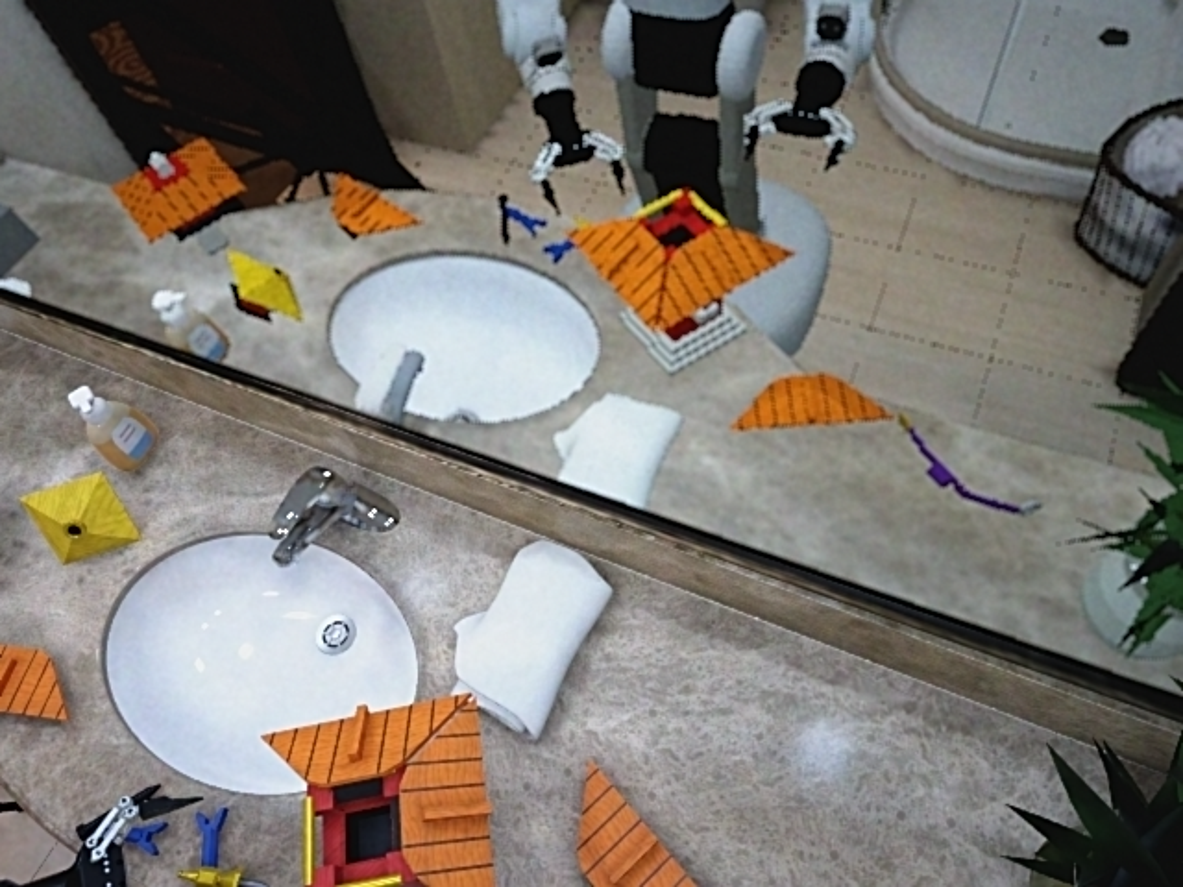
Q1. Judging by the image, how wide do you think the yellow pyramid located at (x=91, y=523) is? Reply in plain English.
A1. Maybe 0.117 meters.

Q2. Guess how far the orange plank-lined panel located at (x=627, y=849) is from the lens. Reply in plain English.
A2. 0.942 meters from the camera.

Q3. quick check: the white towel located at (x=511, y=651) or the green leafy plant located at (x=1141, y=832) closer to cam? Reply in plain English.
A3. That's the green leafy plant.

